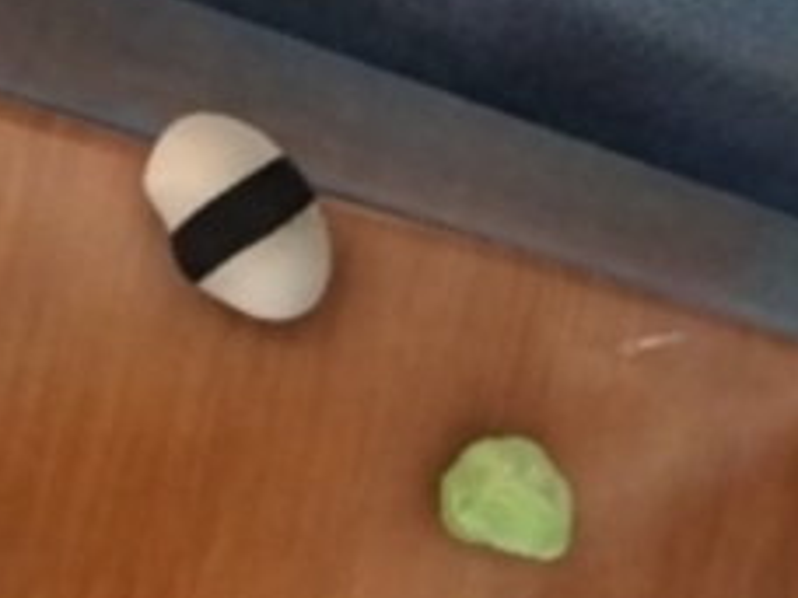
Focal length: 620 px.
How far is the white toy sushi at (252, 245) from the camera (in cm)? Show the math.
Actual size ≈ 5.0 cm
Endpoints: (202, 115), (280, 318)
Size in pixels = √((280 − 202)² + (318 − 115)²) = 217 px
Depth = focal length × actual size ÷ size in pixels = 620 × 5.0 ÷ 217 = 14.3 cm
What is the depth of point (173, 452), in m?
0.177
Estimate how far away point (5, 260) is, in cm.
16.6
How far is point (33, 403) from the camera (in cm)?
16.9
